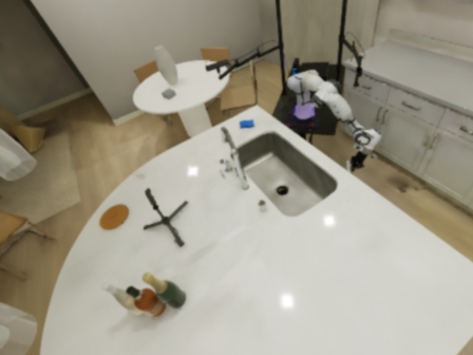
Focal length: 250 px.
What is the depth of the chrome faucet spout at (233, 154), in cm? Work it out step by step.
Real size ≈ 31.4 cm
Edges: (220, 127), (244, 175)
Size in the image = √((244 − 220)² + (175 − 127)²) = 54 px
Depth = focal length × real size / size in the image = 250 × 31.4 / 54 = 145.4 cm
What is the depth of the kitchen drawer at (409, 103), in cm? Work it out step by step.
Real size ≈ 46.5 cm
Edges: (388, 95), (442, 117)
Size in the image = √((442 − 388)² + (117 − 95)²) = 58 px
Depth = focal length × real size / size in the image = 250 × 46.5 / 58 = 200.4 cm
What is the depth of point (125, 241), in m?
1.461
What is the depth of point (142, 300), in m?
1.051
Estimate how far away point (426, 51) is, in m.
2.382
